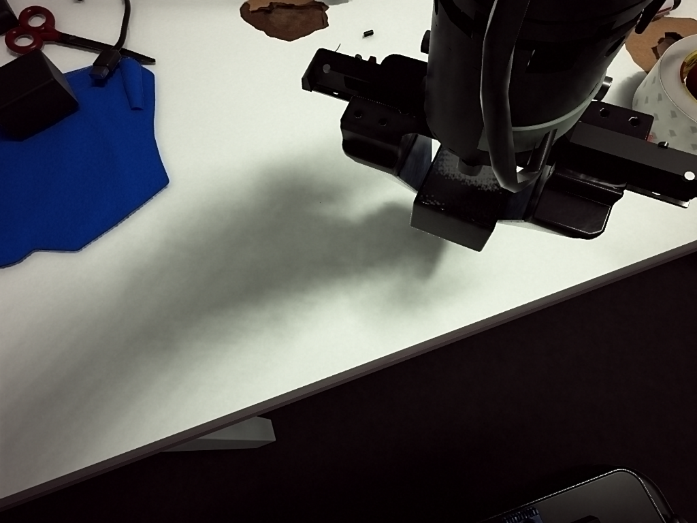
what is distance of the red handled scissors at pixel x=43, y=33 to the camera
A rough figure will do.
Approx. 16 inches.
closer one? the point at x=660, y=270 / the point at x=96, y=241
The point at x=96, y=241.
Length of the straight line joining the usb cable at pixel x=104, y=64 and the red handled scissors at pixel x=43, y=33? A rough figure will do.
Approx. 5 inches.
